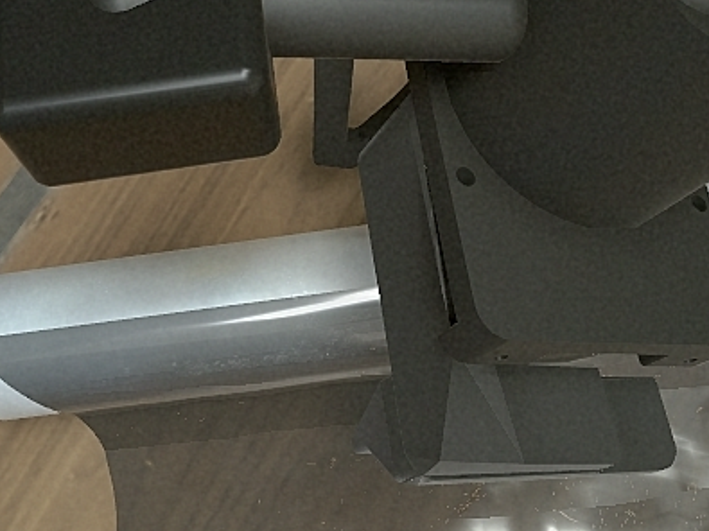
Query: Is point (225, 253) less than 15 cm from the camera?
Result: nope
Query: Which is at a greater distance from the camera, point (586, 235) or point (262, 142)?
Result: point (586, 235)
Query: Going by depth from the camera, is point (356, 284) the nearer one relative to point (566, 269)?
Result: nope
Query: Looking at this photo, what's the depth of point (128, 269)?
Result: about 24.2 cm
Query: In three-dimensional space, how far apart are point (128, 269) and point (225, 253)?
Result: about 2.9 cm
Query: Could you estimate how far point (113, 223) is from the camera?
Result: about 29.6 cm
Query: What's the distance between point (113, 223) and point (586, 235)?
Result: about 19.0 cm
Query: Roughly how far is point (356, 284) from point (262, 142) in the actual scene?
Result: about 11.0 cm
